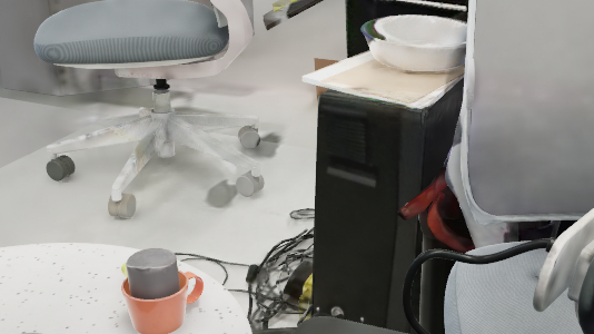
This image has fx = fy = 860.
Query: Quick check: how far is the white bowl at (404, 39) from the surface at (180, 294)? No need to be exact. Write numbers in words.
Result: three feet
Query: Is the white bowl at (404, 39) farther from the camera than the orange mug at (155, 311), or is it the other way around?
Result: the white bowl
Query: From this vantage point, how far off is the chair at (77, 32)? No need to be exact. Write numbers in words.
Result: seven feet
Query: What distance is the surface at (124, 244) from the camera at? No need to be exact. Write numbers in words.
Result: seven feet
Query: distance the chair at (77, 32) and the orange mug at (155, 311)
No need to be exact. Write numbers in words.
Result: five feet
Query: Along the viewing direction, how far away is the surface at (439, 32)? No need to be exact. Write numbers in words.
Result: five feet
